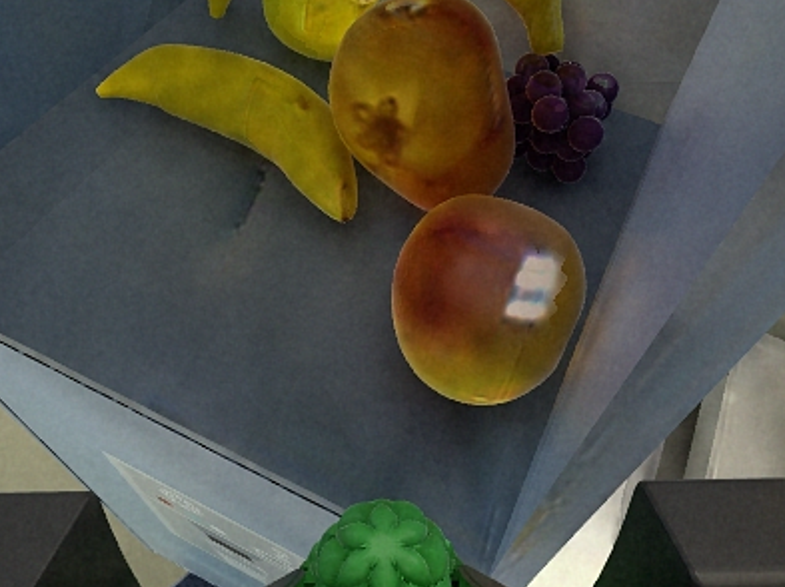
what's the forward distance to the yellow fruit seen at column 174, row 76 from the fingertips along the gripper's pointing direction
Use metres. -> Approx. 0.196 m.
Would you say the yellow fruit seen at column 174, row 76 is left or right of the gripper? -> left
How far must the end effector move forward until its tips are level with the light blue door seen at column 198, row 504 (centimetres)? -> 14.4 cm ahead.
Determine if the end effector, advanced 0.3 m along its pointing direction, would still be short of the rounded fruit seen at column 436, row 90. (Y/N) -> N
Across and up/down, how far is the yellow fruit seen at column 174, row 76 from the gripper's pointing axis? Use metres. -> Aligning the claw with the yellow fruit seen at column 174, row 76 in gripper coordinates takes 0.087 m to the left and 0.079 m up.
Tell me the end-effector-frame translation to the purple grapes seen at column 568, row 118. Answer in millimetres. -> Using the gripper's own axes, the move from the fingertips to the purple grapes seen at column 568, row 118 is 80 mm to the right, 64 mm up and 175 mm forward.
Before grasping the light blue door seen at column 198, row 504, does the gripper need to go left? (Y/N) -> Y
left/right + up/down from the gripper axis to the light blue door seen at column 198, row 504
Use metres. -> The gripper should go 0.092 m to the left and 0.114 m down.
